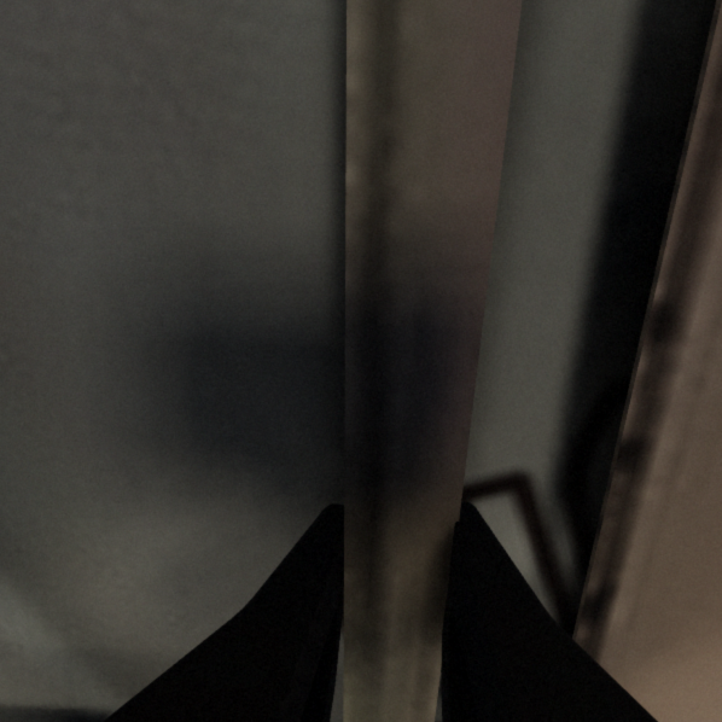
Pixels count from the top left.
- The spot at pixel (303, 108) and the spot at pixel (386, 717): how much farther off is the second one, in centimeters? No need to be exact.
- 2 centimeters
- Now determine: the spot at pixel (92, 256) or the spot at pixel (533, 566), which is farther from the camera?
- the spot at pixel (533, 566)
- So how far away from us is the spot at pixel (444, 437) in this picture, in centimeters? No need to be exact.
- 9 centimeters
- If you stretched a string from the spot at pixel (444, 437) straight to the spot at pixel (533, 566), how long would it be, in centimeters? No need to be exact.
- 5 centimeters
- Between the spot at pixel (696, 277) and the spot at pixel (366, 676), what's closest to the camera?
- the spot at pixel (696, 277)
